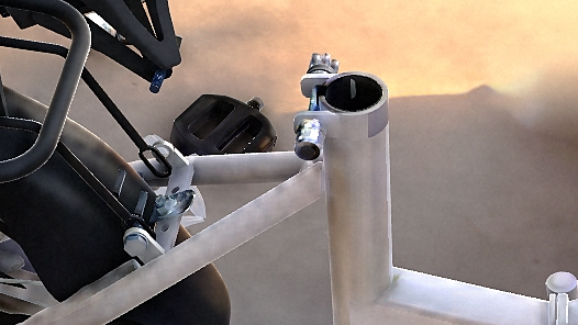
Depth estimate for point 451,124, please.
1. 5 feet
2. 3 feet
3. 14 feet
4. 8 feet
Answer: 1
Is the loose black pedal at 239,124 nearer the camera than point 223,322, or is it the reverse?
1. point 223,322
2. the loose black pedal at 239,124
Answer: 1
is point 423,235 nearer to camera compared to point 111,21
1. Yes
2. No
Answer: 2
